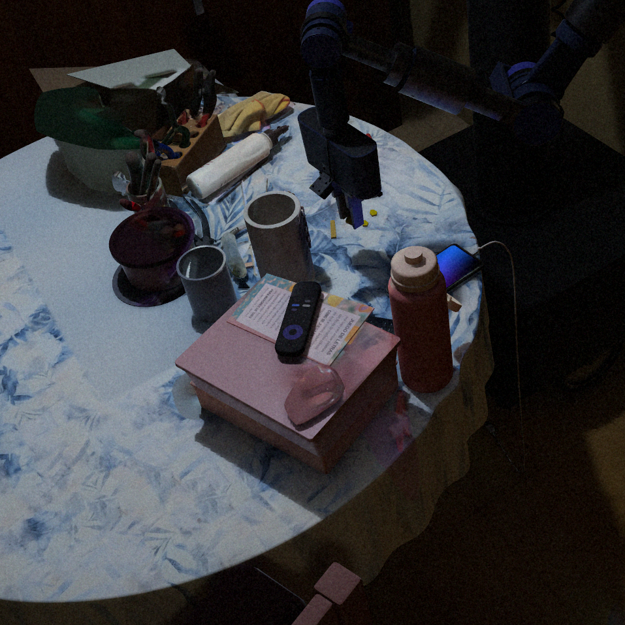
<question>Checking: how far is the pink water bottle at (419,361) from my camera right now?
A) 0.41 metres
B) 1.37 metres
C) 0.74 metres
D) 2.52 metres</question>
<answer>B) 1.37 metres</answer>
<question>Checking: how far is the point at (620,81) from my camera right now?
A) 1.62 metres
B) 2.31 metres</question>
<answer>B) 2.31 metres</answer>
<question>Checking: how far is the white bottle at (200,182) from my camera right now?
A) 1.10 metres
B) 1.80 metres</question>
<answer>B) 1.80 metres</answer>
